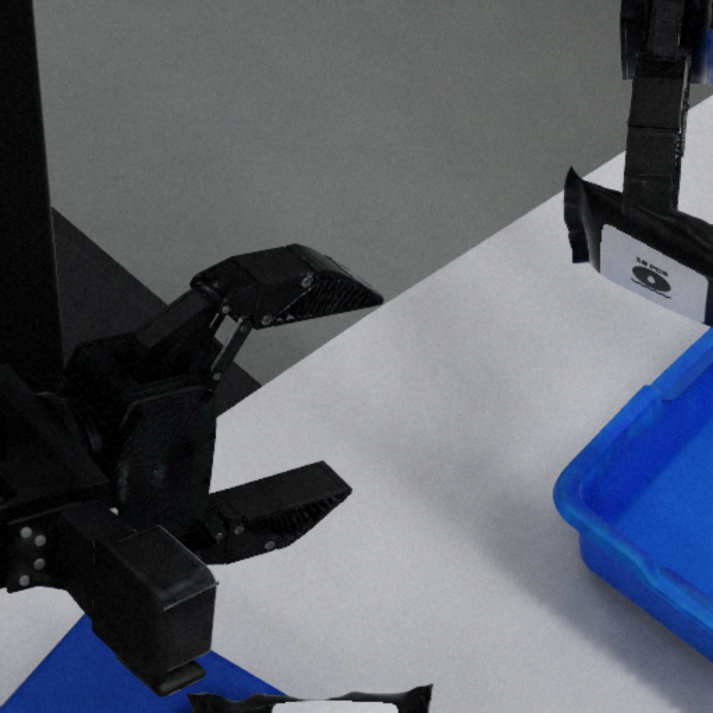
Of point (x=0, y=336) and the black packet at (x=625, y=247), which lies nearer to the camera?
black packet at (x=625, y=247)
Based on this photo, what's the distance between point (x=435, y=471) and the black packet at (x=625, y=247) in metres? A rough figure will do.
0.3
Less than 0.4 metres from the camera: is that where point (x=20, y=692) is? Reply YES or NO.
NO
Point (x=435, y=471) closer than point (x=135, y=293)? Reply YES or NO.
YES
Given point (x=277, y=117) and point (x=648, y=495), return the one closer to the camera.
point (x=648, y=495)
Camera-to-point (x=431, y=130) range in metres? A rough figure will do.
2.5
